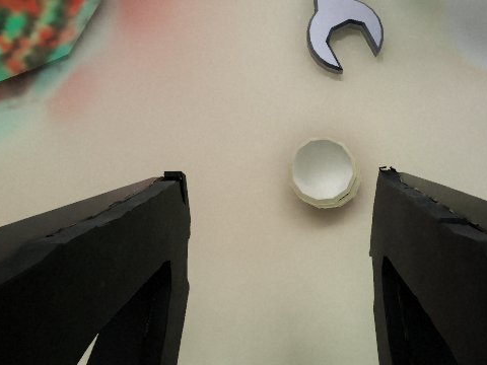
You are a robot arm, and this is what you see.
Tell me how far into the scene the off-white button seen at (x=318, y=159) sits, measured from the camera. Measure in cm. Spell it out.
Answer: Eleven centimetres
Please estimate how far the wrench seen at (x=340, y=18) lies from the off-white button seen at (x=318, y=159). Measure in cm. Spell it out.
Answer: Four centimetres
